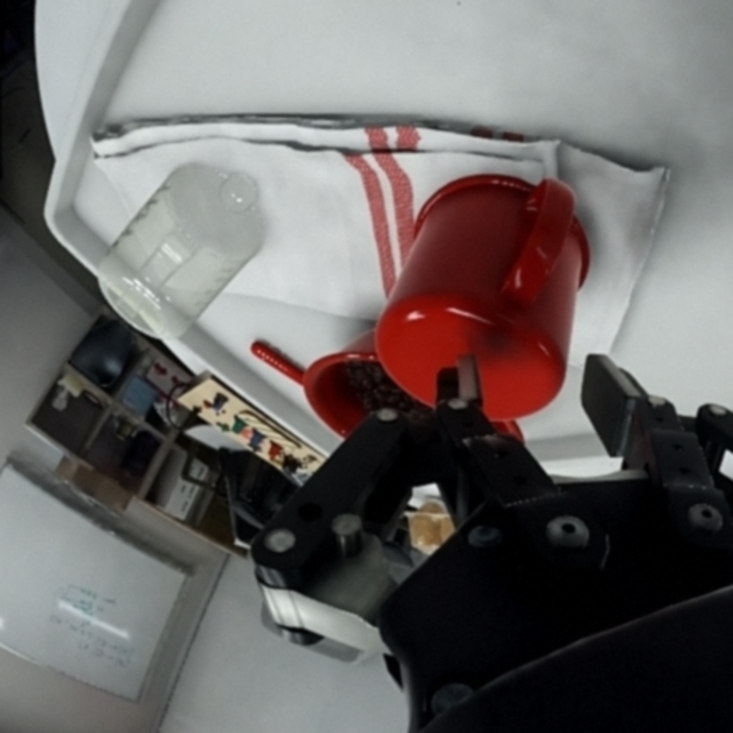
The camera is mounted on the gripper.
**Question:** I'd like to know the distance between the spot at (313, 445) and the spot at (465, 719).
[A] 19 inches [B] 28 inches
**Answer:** A

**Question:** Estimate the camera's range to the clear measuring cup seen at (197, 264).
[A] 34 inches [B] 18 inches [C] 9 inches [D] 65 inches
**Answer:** C

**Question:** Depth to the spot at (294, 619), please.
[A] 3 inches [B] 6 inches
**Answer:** A

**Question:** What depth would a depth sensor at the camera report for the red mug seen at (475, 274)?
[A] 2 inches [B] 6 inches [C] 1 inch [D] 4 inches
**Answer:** B

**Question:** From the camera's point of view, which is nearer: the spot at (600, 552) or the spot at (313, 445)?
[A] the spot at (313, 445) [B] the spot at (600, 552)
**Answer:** B

